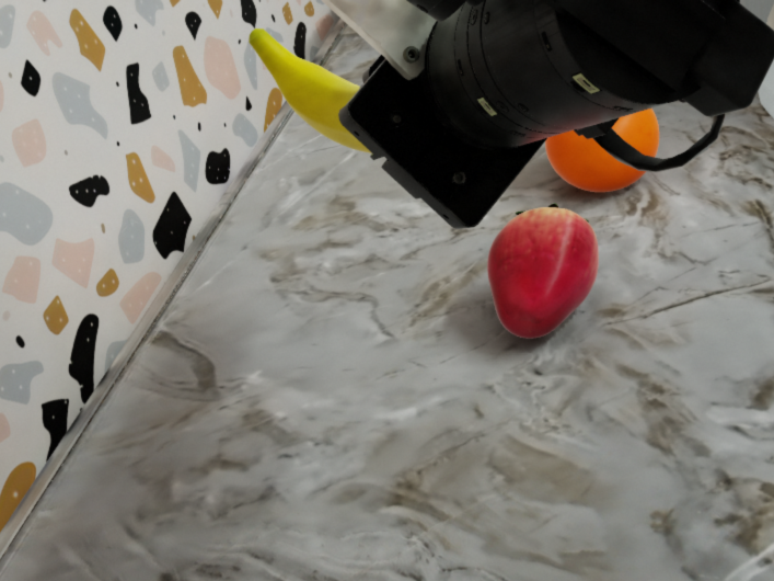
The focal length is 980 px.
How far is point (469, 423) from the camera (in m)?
0.481
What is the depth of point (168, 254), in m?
0.728
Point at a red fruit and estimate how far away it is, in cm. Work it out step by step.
Location: (544, 289)
Edges: (530, 209), (558, 325)
Span in pixels = sqrt((558 - 530)**2 + (325 - 209)**2) = 119 px
Physical span ~ 6.7 cm
Depth = focal length * physical span / span in pixels = 980 * 6.7 / 119 = 55.2 cm
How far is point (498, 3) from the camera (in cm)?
28.5
